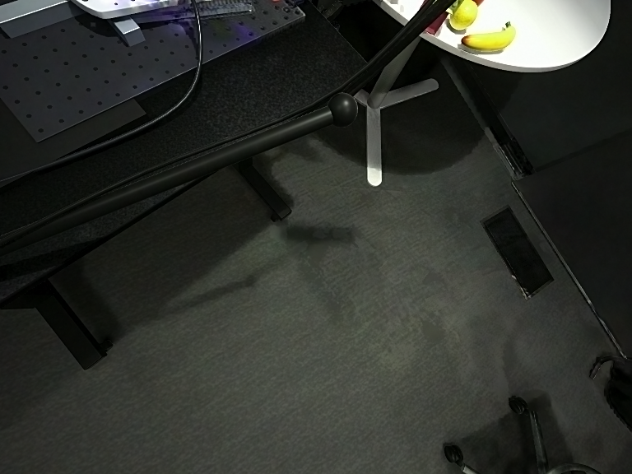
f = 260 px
**The chair @ (542,457) closer than point (520,10)? Format: JSON**
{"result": false}

**What's the distance to the yellow banana @ (486,41) from the camera position? Give it in centimeters. Format: JSON**
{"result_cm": 59.9}

**In terms of distance from the camera, does point (428,178) exceed point (451,67)? Format: JSON**
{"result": false}

**Which is nearer to us in this shot, point (193,163) or point (391,226)? Format: JSON**
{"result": "point (193,163)"}

**what depth is point (401,46) at
Give it in centimeters. Format: JSON**
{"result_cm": 23.0}

**Please give distance of the chair @ (542,457) from the yellow banana @ (486,41). Give it in centimeters. Format: JSON**
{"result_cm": 152.0}

**Along the viewing direction, how far away is point (434,253)? Give it in centimeters. Format: JSON**
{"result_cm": 132.5}

